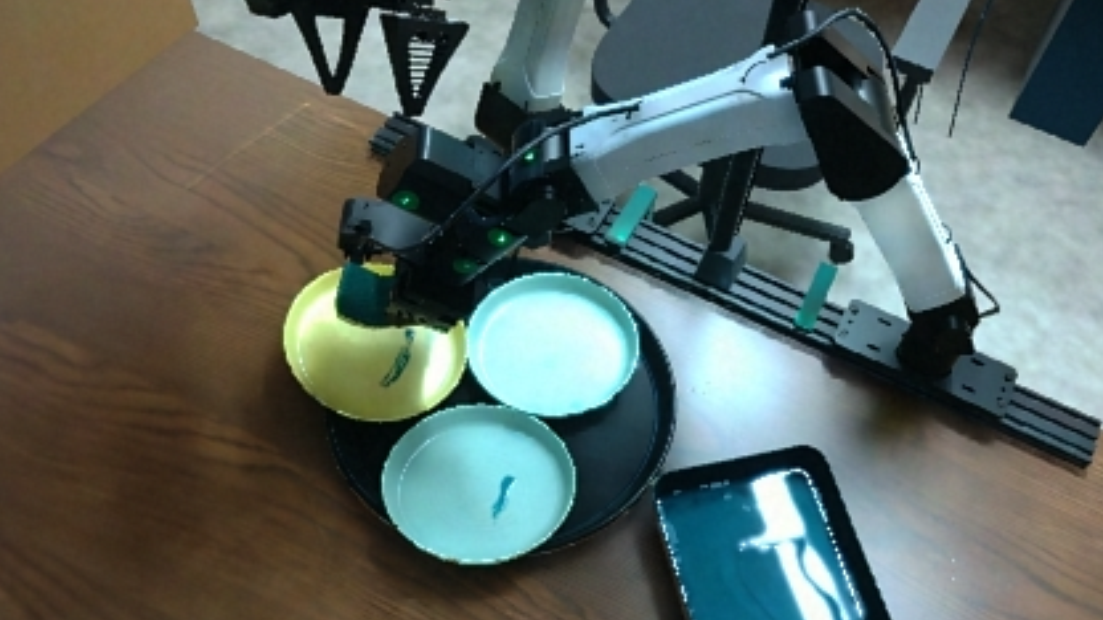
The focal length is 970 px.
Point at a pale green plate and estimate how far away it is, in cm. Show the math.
Location: (430, 491)
Edge pixels: (381, 484), (575, 484)
Span in pixels = 575 - 381 = 194 px
True span ≈ 18.6 cm
Distance from the camera = focal length · true span / span in pixels = 970 · 18.6 / 194 = 93.0 cm
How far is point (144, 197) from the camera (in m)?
1.116
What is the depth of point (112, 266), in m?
1.063
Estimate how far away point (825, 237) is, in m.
2.060
